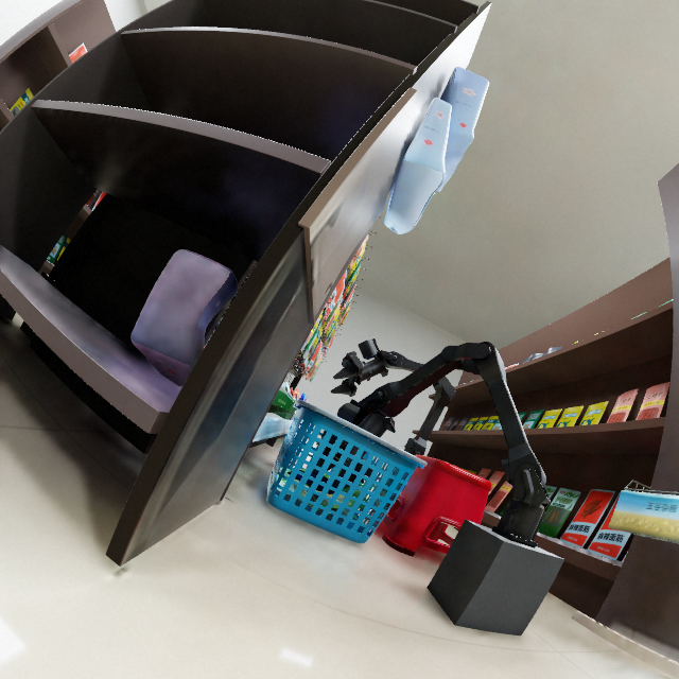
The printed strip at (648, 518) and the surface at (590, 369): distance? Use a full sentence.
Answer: The actual distance between the printed strip at (648, 518) and the surface at (590, 369) is close to 113.3 cm.
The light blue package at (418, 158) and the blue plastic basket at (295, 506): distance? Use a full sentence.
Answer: The actual distance between the light blue package at (418, 158) and the blue plastic basket at (295, 506) is close to 64.2 cm.
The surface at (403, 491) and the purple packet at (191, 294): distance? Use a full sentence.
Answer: The actual distance between the surface at (403, 491) and the purple packet at (191, 294) is close to 73.6 cm.
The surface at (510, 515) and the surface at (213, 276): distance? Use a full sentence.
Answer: The actual distance between the surface at (510, 515) and the surface at (213, 276) is close to 55.9 cm.
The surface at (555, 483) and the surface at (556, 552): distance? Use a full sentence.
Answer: The actual distance between the surface at (555, 483) and the surface at (556, 552) is close to 64.7 cm.
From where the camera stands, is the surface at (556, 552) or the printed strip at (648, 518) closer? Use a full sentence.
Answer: Depth-wise, of the surface at (556, 552) and the printed strip at (648, 518), the nearer is the printed strip at (648, 518).
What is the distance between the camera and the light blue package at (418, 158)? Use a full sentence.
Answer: In this image, the depth of the light blue package at (418, 158) is roughly 47.0 cm.
